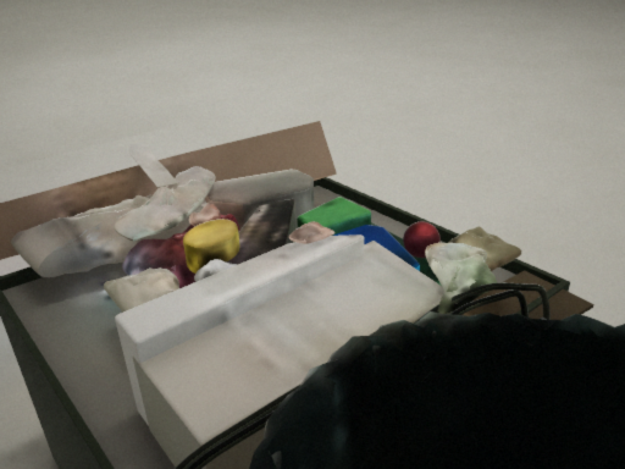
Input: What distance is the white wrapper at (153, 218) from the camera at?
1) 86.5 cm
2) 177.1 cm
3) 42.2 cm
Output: 3
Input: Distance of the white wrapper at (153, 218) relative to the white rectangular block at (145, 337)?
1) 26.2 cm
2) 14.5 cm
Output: 2
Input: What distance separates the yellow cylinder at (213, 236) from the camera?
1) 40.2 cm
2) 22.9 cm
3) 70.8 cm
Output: 1
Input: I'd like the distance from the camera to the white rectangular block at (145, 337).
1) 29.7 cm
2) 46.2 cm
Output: 1
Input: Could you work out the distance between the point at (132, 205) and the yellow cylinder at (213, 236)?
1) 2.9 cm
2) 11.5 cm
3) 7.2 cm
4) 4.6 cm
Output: 2
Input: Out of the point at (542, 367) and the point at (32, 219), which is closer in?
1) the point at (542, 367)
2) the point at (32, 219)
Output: 1
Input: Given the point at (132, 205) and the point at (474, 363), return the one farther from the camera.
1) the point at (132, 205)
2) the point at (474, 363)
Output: 1
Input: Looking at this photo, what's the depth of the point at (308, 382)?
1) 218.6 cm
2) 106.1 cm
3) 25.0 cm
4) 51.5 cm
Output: 3
